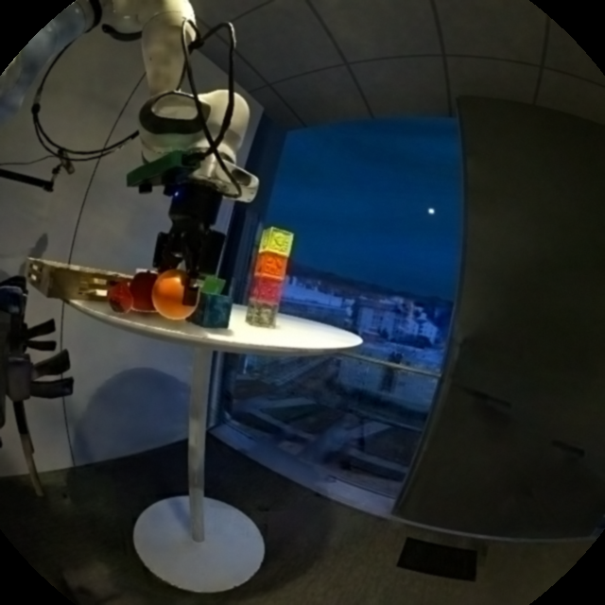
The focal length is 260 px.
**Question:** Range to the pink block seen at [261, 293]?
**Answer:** Approximately 544 mm.

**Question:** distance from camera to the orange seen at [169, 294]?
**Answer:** Approximately 311 mm.

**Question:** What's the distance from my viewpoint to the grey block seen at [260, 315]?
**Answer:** Approximately 545 mm.

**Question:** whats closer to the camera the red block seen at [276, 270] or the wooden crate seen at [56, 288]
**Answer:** The wooden crate.

